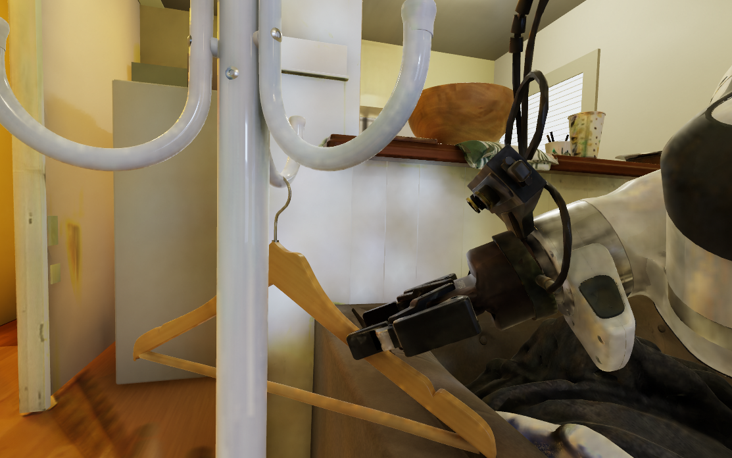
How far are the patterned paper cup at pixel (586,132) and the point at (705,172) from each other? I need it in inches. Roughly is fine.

35 inches.

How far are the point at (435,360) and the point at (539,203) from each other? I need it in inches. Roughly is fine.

25 inches.

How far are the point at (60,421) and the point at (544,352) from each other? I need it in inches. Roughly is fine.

76 inches.

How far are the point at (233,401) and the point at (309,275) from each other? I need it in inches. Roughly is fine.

5 inches.

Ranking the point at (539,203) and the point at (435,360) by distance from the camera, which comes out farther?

The point at (539,203).

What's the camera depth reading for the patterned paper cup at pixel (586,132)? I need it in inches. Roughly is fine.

37 inches.

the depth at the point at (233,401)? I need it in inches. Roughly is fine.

11 inches.

